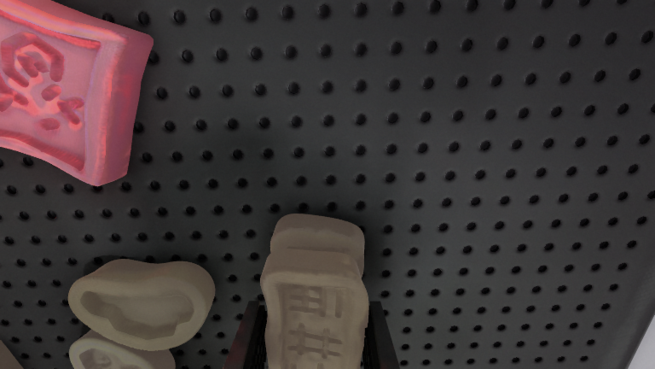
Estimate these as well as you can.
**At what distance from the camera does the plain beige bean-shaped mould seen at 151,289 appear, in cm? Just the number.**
14.6

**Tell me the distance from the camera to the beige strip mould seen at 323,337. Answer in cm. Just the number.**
12.8

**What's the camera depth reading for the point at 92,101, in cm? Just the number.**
11.1

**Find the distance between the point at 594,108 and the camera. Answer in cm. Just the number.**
12.6

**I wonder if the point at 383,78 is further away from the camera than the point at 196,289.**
nope

